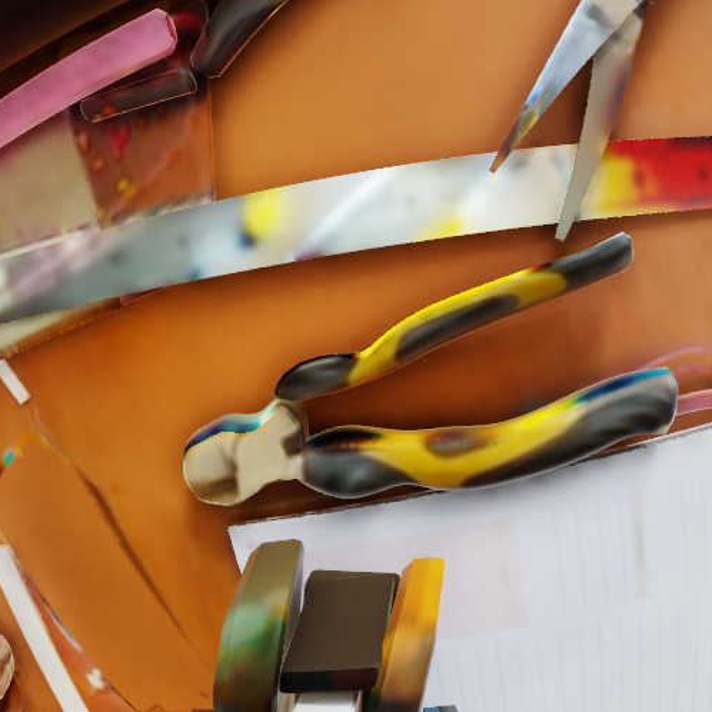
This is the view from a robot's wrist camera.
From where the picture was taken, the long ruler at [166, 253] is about 187 mm away.
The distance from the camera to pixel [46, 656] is 227 mm.
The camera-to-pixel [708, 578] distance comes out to 172 mm.
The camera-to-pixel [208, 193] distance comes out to 183 mm.
